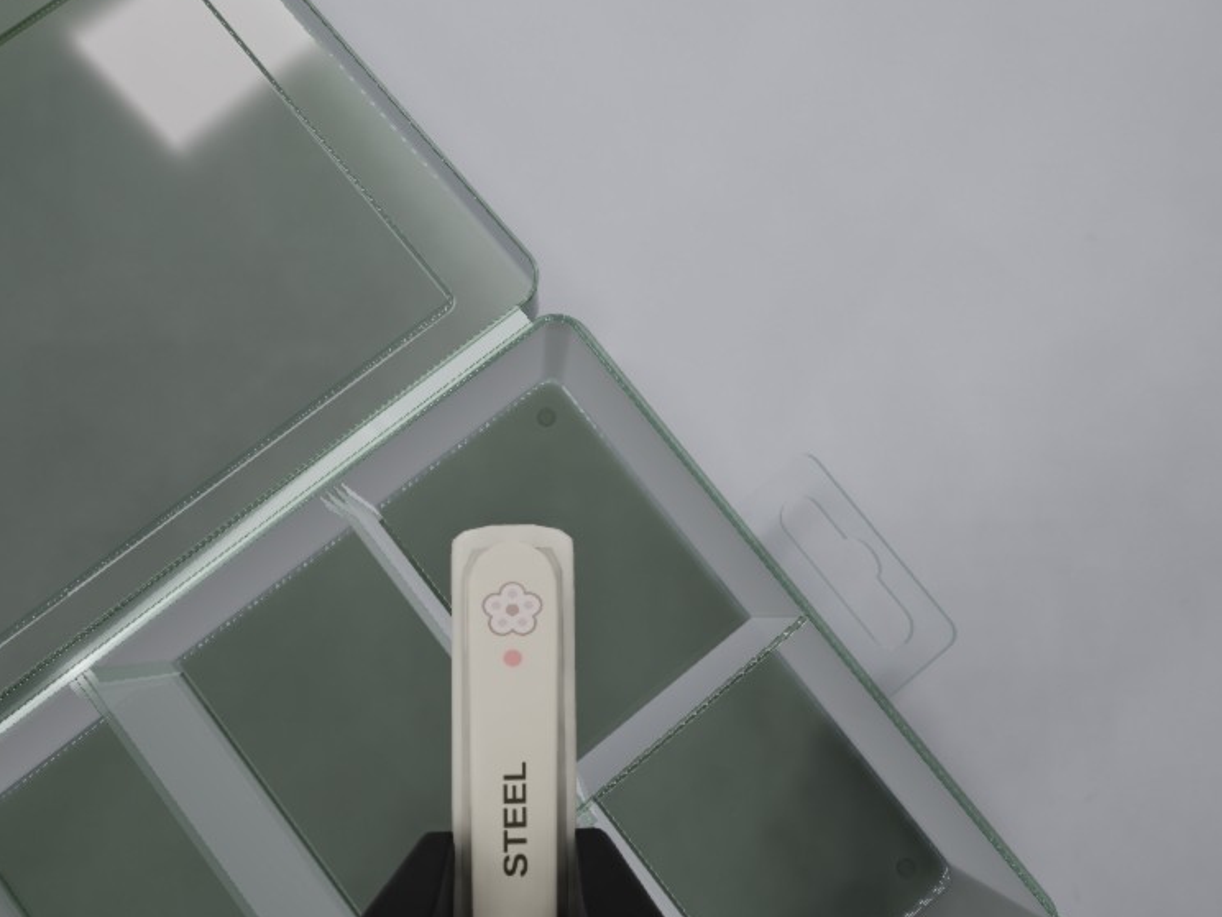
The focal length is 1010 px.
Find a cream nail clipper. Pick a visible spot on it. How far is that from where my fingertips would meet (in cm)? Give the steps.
Where the fingertips would meet: at (515, 876), depth ≈ 10.9 cm
Cream nail clipper: at (524, 787), depth ≈ 10.5 cm
Forward = object depth - fingertip depth = 10.5 - 10.9 = -0.4 cm
Right of the fingertips ≈ 0.1 cm
Down from the fingertips ≈ -1.0 cm
Straight-line distance = sqrt(forward^2 + right^2 + down^2) = sqrt((-0.4)^2 + 0.1^2 + (-1.0)^2) = 1.1 cm
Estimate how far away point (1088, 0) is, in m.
0.226
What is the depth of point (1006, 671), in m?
0.203
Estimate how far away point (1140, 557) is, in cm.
20.7
